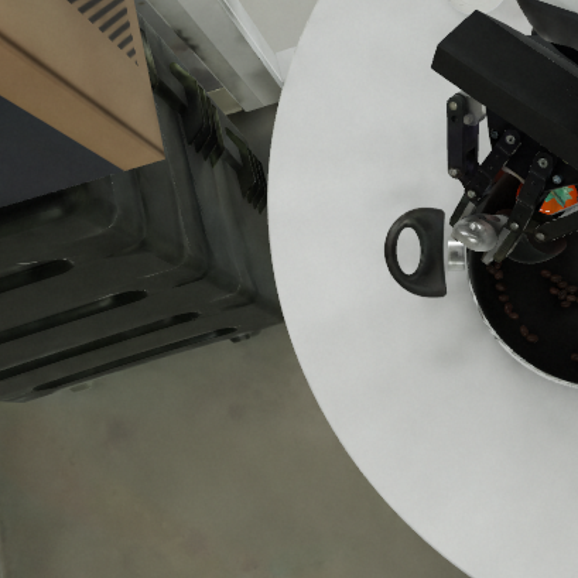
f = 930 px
How far is point x=329, y=543 from me, looking through this camera?
Answer:
1654 mm
4000 mm — is point x=68, y=383 closer than that to the camera? Write 1 for yes and 0 for no.
Answer:
1
Report the point-to-point distance between the black pot seen at x=533, y=308 and point x=510, y=376.
Answer:
70 mm
please estimate depth for the black pot seen at x=533, y=308
Answer:
904 mm
